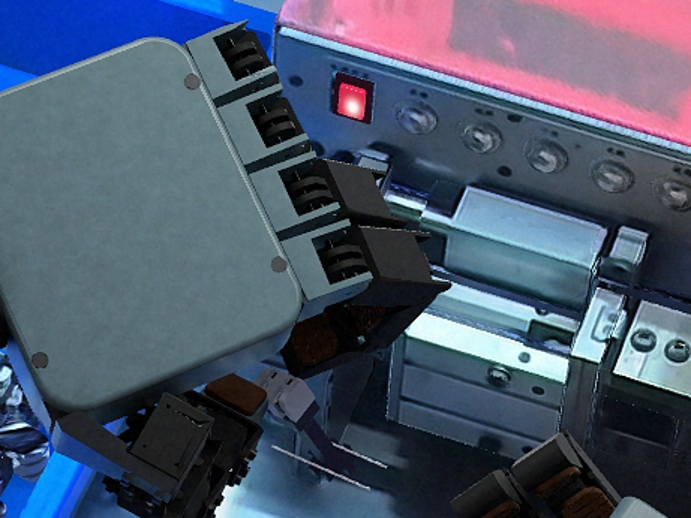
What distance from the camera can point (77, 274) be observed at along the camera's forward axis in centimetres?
108.4

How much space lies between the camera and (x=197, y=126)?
110.6cm

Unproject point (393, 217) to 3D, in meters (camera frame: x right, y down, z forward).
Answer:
(0.016, -0.014, 1.152)

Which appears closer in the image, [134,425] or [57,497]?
[134,425]

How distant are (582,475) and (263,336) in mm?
224

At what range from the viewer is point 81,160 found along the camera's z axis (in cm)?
109.6

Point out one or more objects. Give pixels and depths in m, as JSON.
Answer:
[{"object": "grey component", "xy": [323, 452], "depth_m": 1.208}]

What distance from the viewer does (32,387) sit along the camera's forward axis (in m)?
1.080

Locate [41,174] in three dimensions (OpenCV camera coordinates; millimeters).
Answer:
(-96, -27, 1093)

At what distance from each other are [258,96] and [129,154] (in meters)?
0.047

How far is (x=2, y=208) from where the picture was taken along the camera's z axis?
3.568 feet

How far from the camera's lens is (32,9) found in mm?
1629

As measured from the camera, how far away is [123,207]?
3.588 ft

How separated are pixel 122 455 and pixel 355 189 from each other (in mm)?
131

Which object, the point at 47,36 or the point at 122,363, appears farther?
the point at 47,36

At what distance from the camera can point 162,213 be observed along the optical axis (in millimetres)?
1095
